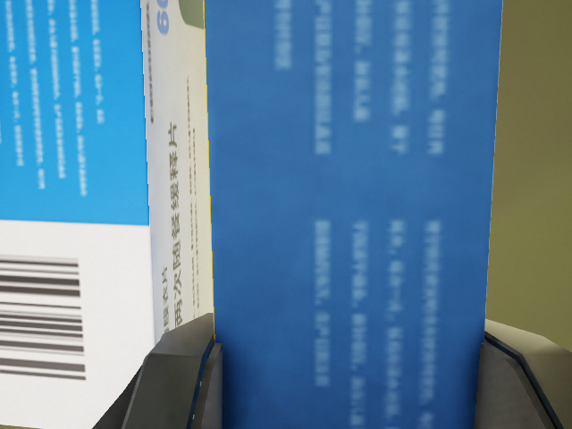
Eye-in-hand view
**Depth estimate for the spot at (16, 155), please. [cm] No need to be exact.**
15

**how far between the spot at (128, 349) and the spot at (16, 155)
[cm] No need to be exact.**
5

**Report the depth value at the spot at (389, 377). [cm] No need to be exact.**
9

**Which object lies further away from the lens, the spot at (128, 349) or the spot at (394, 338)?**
spot at (128, 349)

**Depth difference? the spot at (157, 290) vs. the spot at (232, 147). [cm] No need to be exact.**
7

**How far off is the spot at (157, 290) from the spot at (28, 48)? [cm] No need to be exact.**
6

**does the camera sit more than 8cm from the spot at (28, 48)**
yes

